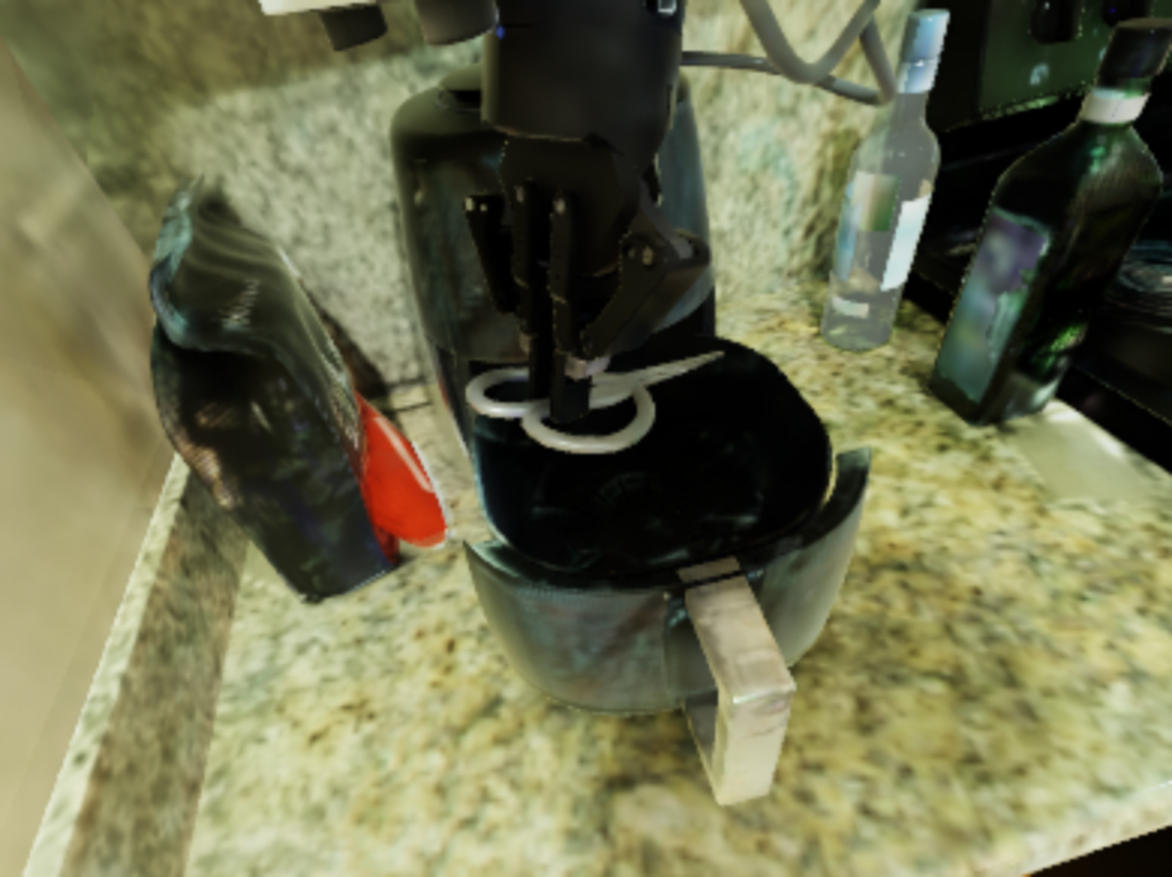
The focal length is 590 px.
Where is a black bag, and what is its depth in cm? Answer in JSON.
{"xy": [299, 467], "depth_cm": 47.5}
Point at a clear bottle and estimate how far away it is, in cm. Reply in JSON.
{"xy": [894, 157], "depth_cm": 52.7}
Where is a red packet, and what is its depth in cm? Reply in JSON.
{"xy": [398, 500], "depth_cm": 53.3}
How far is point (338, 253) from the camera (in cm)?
62.9
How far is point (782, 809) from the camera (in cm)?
36.0
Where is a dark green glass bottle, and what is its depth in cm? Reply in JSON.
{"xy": [1083, 181], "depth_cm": 40.6}
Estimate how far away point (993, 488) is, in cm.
50.3
